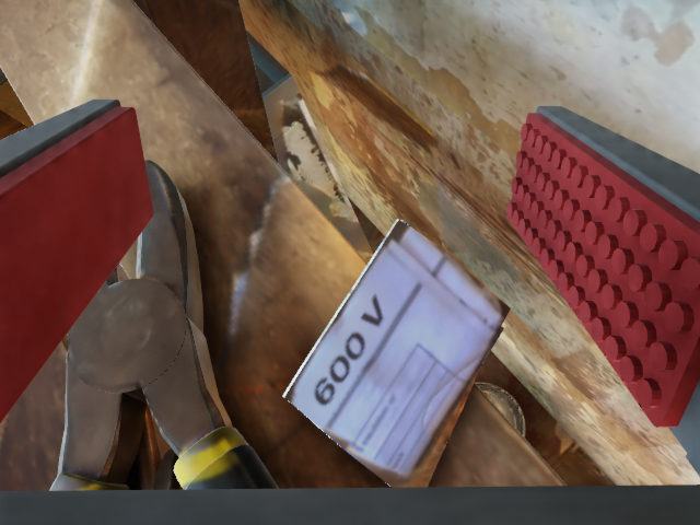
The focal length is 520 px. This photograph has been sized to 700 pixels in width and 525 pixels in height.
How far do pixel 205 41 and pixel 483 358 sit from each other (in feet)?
0.79

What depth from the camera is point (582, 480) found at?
0.78m

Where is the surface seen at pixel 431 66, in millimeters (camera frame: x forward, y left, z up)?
(375, -59, 142)

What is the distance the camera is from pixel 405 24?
36.6 centimetres

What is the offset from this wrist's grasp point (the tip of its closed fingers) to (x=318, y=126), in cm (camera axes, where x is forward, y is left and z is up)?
(72.4, 4.6, 19.6)

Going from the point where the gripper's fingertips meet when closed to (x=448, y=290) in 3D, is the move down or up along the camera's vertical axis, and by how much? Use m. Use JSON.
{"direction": "down", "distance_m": 0.028}

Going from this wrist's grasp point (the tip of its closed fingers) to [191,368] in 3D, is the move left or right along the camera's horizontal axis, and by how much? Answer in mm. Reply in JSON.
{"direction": "left", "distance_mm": 31}

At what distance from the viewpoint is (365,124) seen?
0.61 m

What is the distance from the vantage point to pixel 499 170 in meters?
0.40

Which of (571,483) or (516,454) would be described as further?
(571,483)

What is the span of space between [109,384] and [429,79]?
13.45 inches

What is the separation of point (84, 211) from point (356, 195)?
2.935 feet

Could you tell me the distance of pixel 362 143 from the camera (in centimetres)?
67.7

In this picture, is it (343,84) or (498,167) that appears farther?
(343,84)

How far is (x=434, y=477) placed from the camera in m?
0.11

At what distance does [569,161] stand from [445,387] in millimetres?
56

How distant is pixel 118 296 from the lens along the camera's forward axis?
0.12 metres

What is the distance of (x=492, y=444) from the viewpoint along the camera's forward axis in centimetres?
11.4

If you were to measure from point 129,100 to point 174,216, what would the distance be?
6.7 centimetres

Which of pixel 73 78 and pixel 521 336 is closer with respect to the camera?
pixel 73 78

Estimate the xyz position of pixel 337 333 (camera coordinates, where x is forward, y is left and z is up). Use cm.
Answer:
(9.7, 0.2, -1.3)

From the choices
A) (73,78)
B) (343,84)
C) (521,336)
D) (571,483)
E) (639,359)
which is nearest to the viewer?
(639,359)

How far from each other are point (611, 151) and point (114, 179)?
0.246 ft

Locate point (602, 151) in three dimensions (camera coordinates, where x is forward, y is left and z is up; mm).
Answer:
(72, -35, 15)

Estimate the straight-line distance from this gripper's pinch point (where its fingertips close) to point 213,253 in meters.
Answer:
0.06

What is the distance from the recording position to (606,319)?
2.63 inches

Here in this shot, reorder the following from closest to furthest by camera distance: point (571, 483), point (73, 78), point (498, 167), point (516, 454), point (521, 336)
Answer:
point (516, 454)
point (73, 78)
point (498, 167)
point (521, 336)
point (571, 483)
